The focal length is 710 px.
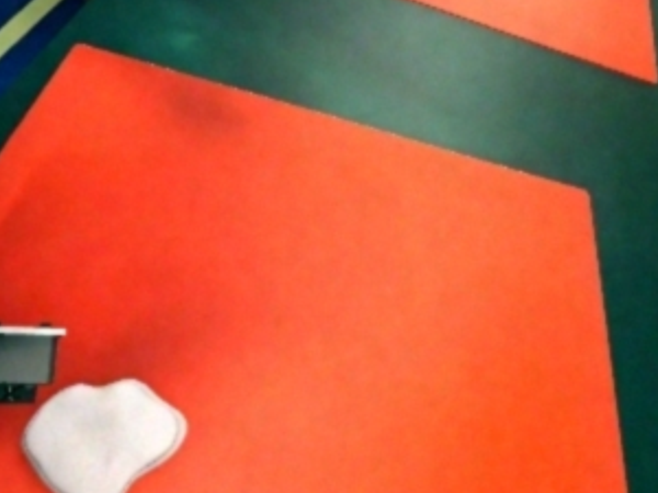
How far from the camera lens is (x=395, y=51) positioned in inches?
21.47

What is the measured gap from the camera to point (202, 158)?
43.3cm

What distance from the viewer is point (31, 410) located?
32.4 centimetres

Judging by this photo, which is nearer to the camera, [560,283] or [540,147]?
[560,283]

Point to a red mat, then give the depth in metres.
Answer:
[562,1], 0.644 metres

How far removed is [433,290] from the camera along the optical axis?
0.419 meters

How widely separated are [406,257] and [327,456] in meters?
0.131

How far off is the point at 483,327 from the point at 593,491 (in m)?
0.096

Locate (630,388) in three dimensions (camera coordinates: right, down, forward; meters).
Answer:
(0.168, 0.078, 0.418)

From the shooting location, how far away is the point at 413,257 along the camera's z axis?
43.0 centimetres

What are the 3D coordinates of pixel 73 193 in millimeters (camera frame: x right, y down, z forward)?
(-145, -30, 395)

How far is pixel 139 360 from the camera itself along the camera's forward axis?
13.80 inches

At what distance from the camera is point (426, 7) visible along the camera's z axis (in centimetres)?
59.1

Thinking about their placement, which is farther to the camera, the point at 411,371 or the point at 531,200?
the point at 531,200

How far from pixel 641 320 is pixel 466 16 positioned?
289mm

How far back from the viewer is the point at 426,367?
15.33 inches

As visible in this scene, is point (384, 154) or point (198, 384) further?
point (384, 154)

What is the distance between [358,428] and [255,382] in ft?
0.181
